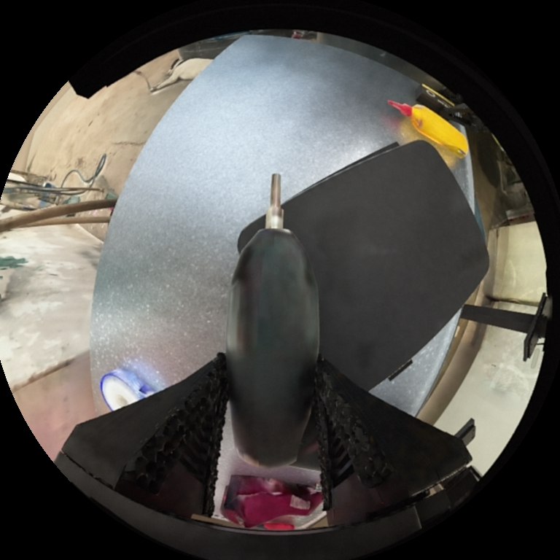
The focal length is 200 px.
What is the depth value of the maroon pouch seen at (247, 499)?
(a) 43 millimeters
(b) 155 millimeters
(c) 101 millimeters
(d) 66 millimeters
b

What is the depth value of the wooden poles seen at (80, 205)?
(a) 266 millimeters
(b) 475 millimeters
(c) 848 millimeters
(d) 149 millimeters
a

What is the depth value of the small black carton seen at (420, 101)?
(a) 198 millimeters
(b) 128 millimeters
a

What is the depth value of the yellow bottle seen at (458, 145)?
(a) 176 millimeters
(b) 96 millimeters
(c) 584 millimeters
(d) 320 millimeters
a

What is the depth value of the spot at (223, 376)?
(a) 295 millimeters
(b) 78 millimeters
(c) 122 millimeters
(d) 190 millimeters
b

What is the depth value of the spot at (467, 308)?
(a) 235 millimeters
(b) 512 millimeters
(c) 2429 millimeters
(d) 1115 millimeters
b

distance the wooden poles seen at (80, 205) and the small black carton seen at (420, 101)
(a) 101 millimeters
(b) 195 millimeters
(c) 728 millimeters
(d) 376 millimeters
c

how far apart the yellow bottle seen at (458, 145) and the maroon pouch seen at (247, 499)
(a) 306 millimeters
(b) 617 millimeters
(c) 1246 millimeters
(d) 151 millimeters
b

